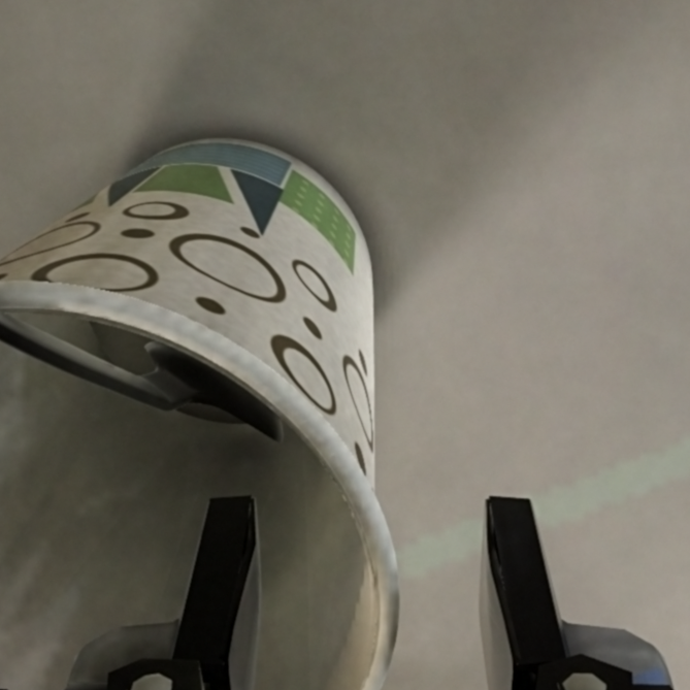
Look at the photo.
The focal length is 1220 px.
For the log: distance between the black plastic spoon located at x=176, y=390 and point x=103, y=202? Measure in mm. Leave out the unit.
34
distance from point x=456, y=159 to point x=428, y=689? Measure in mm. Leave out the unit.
139
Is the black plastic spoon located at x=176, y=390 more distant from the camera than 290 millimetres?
No
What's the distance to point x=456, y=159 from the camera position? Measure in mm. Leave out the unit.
246
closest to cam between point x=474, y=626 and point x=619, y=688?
point x=619, y=688
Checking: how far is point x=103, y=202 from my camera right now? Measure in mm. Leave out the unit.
202
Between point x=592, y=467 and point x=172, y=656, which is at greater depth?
point x=592, y=467
